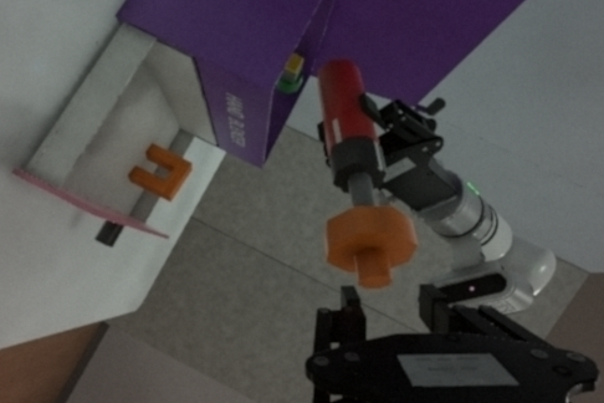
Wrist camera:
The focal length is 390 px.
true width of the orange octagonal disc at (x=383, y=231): 5.1 cm
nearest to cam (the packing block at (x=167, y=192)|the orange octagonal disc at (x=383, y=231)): The orange octagonal disc
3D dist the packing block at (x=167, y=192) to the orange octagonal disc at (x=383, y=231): 24.2 cm
